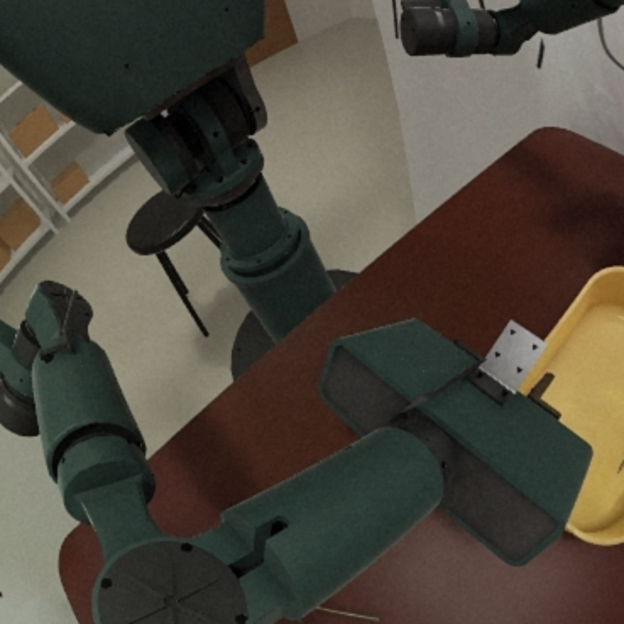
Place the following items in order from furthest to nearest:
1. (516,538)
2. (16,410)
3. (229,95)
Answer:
(229,95) → (16,410) → (516,538)

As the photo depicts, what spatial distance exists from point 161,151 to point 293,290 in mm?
312

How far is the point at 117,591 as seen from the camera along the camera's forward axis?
0.089 m

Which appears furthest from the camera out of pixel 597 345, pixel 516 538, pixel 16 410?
pixel 597 345

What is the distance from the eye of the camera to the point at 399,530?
0.130m

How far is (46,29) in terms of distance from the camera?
0.716 feet

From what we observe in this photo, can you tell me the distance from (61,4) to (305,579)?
40.5cm

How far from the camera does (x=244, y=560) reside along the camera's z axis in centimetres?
11.3

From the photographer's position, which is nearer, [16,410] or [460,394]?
[460,394]

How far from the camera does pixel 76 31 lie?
236 millimetres

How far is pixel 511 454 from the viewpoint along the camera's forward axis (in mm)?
159

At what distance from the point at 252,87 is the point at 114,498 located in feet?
1.470

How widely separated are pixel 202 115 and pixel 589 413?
51.3 centimetres

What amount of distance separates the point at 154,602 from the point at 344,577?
6.2 centimetres

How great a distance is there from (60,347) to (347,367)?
174 millimetres

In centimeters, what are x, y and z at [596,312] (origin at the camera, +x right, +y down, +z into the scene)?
(29.3, -0.1, 33.5)

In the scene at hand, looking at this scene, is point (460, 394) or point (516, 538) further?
point (460, 394)

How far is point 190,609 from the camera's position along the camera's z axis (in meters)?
0.089

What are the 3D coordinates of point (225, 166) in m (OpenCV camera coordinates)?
(-0.112, -0.182, 0.469)

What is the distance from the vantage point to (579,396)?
303mm

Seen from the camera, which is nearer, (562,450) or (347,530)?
(347,530)

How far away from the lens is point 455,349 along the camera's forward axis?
0.235 m

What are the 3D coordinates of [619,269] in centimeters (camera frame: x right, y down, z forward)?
(29.1, -4.3, 29.4)
